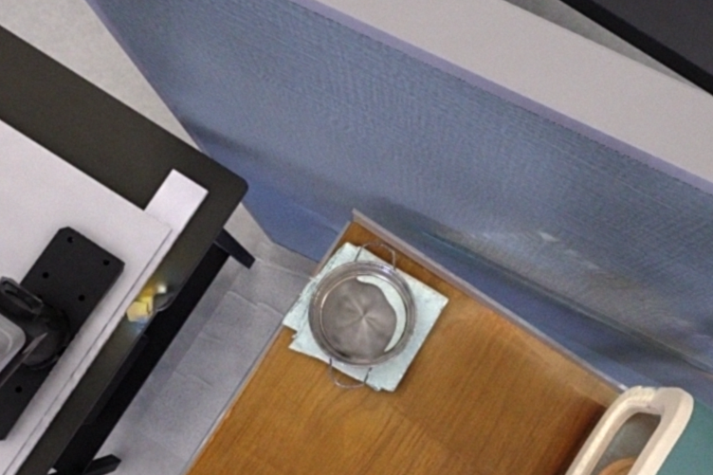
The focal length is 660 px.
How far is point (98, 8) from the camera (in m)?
0.463
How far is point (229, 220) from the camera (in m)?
1.327
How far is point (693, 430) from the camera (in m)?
0.492
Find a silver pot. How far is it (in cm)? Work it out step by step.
Location: (340, 302)
Endpoints: (320, 349), (405, 280)
Size in the image = sqrt((405 - 320)^2 + (349 - 280)^2) = 109 px
Physical size ≈ 10.0 cm
Depth = focal length * physical size / size in the image = 660 * 10.0 / 109 = 60.6 cm
